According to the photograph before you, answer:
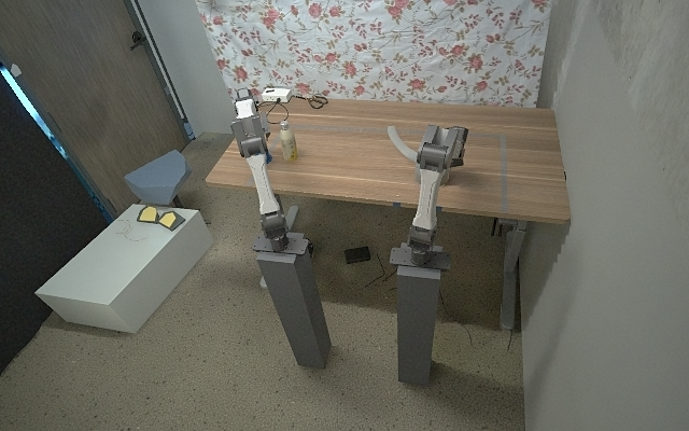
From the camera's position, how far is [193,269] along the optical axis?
2.59m

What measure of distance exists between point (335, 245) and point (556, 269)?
4.390 ft

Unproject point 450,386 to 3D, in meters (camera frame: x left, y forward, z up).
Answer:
(-0.495, 1.945, -0.797)

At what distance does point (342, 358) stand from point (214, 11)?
180.8cm

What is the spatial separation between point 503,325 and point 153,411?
176.1 cm

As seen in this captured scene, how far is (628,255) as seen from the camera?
3.273 ft

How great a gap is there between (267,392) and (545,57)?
7.473 ft

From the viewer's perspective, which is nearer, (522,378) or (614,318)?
(614,318)

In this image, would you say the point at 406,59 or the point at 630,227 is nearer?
the point at 630,227

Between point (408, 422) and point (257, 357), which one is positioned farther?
point (257, 357)

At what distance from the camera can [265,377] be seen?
2.06 m

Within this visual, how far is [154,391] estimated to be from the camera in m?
2.06

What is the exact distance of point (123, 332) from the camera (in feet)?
7.62

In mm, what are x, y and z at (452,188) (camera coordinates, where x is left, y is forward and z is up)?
(-426, 1638, 108)

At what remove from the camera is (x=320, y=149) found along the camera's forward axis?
74.86 inches

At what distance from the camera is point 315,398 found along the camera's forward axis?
6.451 feet

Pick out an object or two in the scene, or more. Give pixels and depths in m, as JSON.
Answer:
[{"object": "bottle", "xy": [289, 141], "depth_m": 1.783}, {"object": "white power strip", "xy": [284, 97], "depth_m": 2.201}, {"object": "grey duct tape", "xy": [410, 154], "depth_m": 1.778}, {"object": "white rectangular box", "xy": [109, 286], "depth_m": 2.172}]

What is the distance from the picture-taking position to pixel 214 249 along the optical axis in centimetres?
269.3
